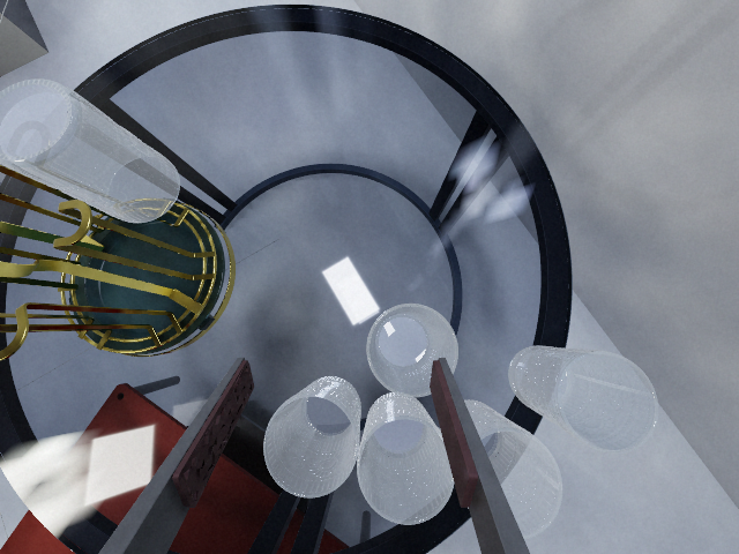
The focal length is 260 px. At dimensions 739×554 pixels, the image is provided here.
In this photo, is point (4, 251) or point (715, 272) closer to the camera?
point (4, 251)

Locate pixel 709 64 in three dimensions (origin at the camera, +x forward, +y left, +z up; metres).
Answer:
(0.329, -0.426, 0.267)

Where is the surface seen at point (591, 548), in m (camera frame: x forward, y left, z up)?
(0.644, -0.546, -0.668)

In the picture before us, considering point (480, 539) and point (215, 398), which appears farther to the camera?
point (215, 398)

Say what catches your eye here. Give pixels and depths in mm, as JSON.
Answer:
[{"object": "clear drinking glass", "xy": [404, 347], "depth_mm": 311}, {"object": "gold cup rack", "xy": [129, 293], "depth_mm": 328}]

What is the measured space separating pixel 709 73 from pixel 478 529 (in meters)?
0.578

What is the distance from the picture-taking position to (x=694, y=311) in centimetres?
49.6

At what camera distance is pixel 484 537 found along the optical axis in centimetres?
8.1

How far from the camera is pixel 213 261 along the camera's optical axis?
1.052 feet

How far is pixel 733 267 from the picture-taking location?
1.351 feet

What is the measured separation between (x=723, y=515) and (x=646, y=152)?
92.0 cm

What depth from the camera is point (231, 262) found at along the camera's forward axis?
331mm

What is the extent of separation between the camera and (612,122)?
1.482 ft

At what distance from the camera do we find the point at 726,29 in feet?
1.000

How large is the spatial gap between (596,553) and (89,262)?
118.3 centimetres

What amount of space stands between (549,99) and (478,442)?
2.226 feet

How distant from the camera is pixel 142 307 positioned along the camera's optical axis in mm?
325

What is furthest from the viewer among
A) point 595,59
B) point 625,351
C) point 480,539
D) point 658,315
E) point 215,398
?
point 625,351
